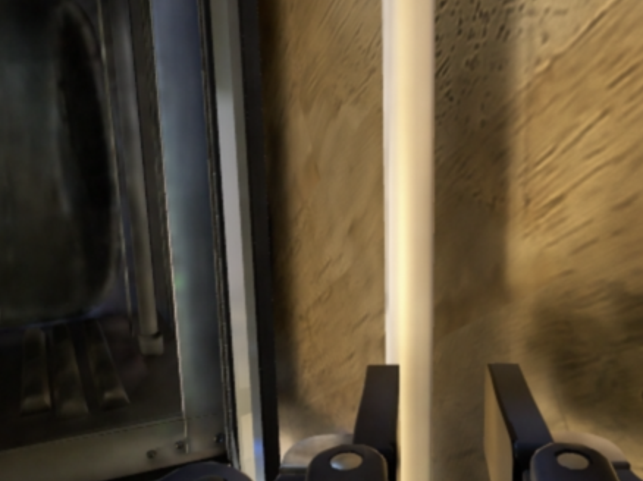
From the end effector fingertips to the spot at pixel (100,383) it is 28.5 centimeters.
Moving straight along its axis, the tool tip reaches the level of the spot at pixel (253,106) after 0.6 centimeters.
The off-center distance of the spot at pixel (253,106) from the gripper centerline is 4.1 centimeters left.
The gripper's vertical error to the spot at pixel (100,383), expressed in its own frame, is 8.7 centimeters down.
